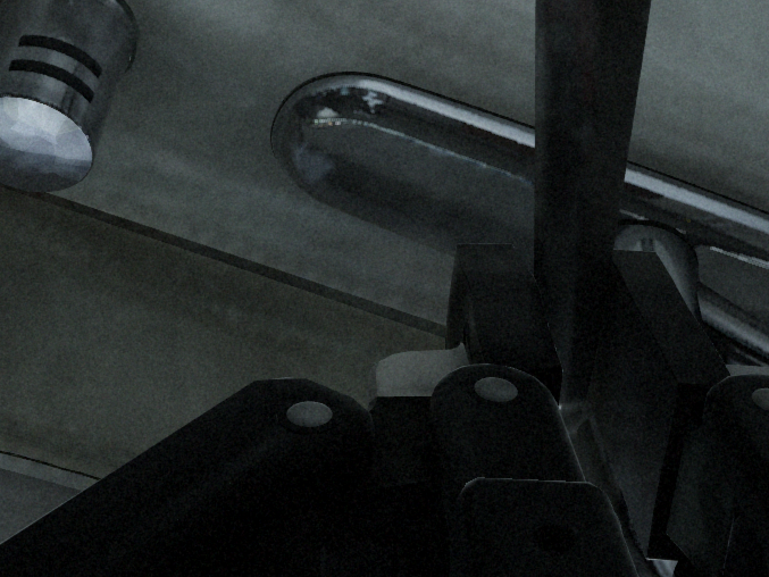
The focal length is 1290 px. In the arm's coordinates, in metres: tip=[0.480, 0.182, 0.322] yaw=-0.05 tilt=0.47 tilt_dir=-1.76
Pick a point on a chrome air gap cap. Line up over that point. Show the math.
Chrome air gap cap: pixel (59, 73)
Going straight down, the gripper lands: above the image
Gap right in the image ≈ -0.115 m
Gap up in the image ≈ -0.114 m
Image right, in the arm's axes = (cos(yaw), sin(yaw)) = (cos(-0.05), sin(-0.05)) = (0.999, -0.050)
Image up, in the arm's axes = (-sin(yaw), cos(yaw)) = (0.050, 0.999)
Move = gap right × image right + gap up × image up = -0.115 × (0.999, -0.050) + (-0.114) × (0.050, 0.999) = (-0.121, -0.108) m
New position = tip + move = (0.480, 0.182) + (-0.121, -0.108) = (0.359, 0.074) m
Length of the move = √((-0.121)² + (-0.108)²) = 0.162 m
Lined up to begin with (within 0.02 m)? 0.162 ≥ 0.02, so no
